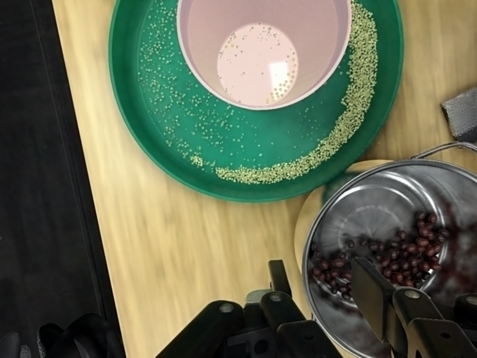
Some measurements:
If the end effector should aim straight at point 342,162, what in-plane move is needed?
Right 0.028 meters, then up 0.053 meters
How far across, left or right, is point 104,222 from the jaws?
Left 0.142 meters
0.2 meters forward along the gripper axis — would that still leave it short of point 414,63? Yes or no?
No
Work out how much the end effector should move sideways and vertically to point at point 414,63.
Right 0.080 meters, then up 0.121 meters
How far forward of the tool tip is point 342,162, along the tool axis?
Approx. 0.057 meters
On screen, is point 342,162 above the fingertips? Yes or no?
Yes
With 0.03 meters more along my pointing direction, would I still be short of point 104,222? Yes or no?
Yes
